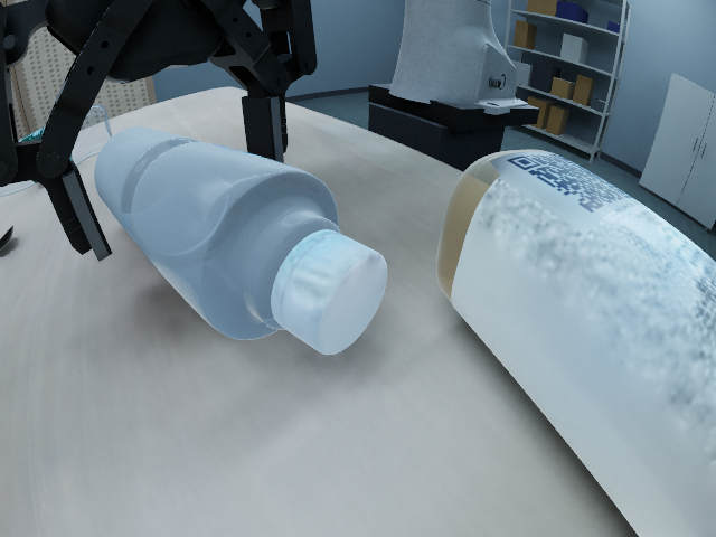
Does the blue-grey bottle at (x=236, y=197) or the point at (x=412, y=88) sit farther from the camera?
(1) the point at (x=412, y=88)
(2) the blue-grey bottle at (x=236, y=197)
(1)
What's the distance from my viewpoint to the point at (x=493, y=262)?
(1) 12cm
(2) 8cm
(2)
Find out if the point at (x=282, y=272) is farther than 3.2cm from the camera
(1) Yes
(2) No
(1)
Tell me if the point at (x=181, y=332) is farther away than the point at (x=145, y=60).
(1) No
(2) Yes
(2)
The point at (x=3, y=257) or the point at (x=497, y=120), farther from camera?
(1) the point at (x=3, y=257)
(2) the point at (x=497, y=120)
(2)
